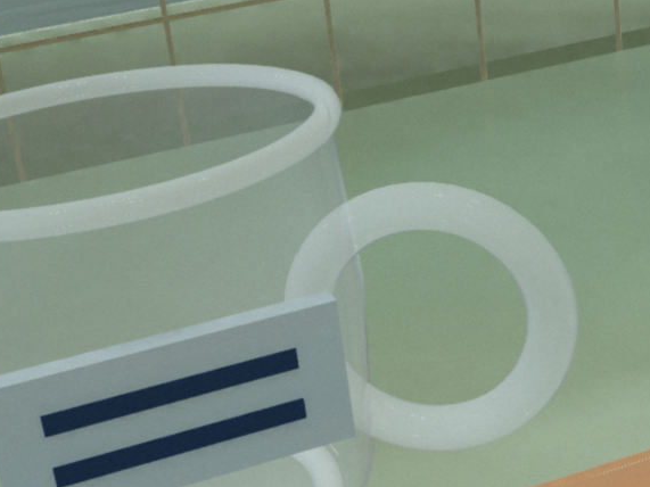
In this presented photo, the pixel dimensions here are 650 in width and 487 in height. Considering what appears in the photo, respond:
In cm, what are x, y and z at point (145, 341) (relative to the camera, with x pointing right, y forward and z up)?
(-2.5, 16.7, -1.3)

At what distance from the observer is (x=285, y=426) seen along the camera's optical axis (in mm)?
175

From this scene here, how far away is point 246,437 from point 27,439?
3.0 cm

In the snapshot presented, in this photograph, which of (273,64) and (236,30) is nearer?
(273,64)

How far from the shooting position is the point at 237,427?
17.2 cm

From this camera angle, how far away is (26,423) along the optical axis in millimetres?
162

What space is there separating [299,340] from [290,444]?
0.63 inches

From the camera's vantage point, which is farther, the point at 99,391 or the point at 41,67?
the point at 41,67

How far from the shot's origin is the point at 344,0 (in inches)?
27.73

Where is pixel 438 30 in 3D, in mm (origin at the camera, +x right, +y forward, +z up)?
(56, 594, 105)

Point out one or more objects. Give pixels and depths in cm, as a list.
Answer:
- clear cup (214, 353): 16.8 cm

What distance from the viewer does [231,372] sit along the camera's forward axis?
0.169m

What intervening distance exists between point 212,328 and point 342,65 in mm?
395

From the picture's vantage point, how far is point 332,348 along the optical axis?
0.173 meters

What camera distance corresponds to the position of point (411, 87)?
513mm

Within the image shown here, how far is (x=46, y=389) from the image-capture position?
161 millimetres

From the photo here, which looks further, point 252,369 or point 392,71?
point 392,71

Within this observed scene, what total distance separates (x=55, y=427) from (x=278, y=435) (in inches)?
1.26
